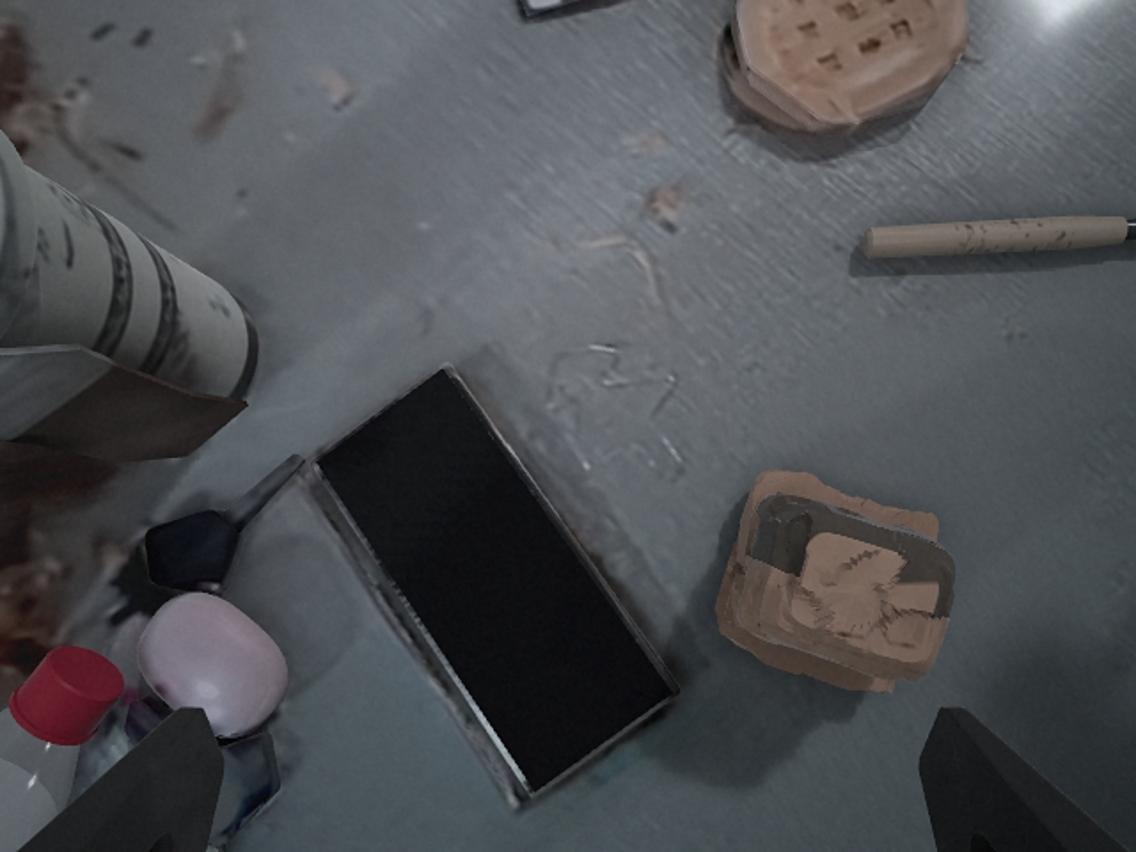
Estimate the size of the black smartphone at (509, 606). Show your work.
Actual size: about 16.5 cm
Edges: (373, 415), (608, 745)
Size in pixels = sqrt((608 - 373)^2 + (745 - 415)^2) = 405 px
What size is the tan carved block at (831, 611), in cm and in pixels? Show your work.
Actual size: about 7.2 cm
Edges: (810, 676), (868, 498)
Size in pixels = sqrt((868 - 810)^2 + (676 - 498)^2) = 187 px
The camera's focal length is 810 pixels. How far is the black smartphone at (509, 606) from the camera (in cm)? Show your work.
Distance = focal length * actual size / size in pixels = 810 * 16.5 / 405 = 33.0 cm
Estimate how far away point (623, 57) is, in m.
0.359
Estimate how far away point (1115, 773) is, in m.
0.306
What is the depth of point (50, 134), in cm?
38.7
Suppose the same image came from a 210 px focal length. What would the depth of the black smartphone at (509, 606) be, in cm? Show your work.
Distance = focal length * actual size / size in pixels = 210 * 16.5 / 405 = 8.6 cm
